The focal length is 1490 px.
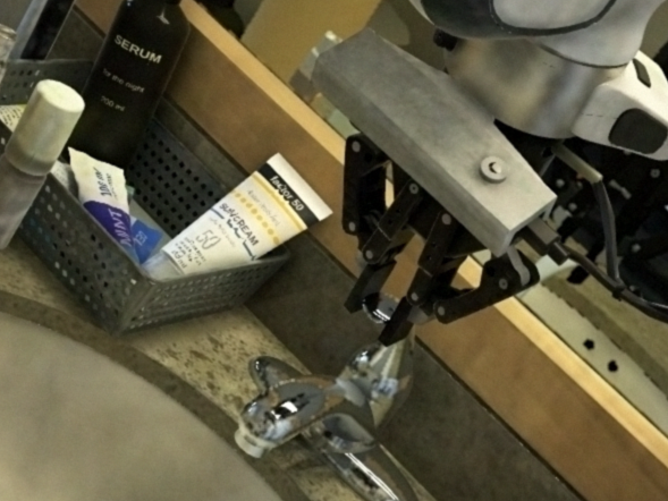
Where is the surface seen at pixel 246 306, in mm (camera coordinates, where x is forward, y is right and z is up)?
(1081, -63, -41)

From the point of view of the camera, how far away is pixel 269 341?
3.477 feet

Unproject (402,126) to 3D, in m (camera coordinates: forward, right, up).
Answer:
(0.707, 0.032, 0.059)

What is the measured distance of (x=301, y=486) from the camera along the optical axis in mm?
942

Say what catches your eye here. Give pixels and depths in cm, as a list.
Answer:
- white tube (278,203): 102.6 cm
- small bottle (9,187): 93.9 cm

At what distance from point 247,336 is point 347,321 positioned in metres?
0.07

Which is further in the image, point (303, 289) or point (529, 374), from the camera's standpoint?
point (303, 289)

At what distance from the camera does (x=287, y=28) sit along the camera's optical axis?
1.05 m

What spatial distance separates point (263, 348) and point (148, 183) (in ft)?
0.54

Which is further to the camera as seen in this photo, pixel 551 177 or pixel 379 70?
pixel 551 177

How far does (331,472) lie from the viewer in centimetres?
97.3

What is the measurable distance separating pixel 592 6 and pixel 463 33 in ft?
0.20

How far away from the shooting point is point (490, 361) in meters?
0.98

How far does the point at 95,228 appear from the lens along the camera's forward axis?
0.95 meters

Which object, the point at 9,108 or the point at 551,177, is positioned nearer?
the point at 551,177

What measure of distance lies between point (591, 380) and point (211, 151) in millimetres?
325

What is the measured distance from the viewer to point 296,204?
102.9 centimetres

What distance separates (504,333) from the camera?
969 mm
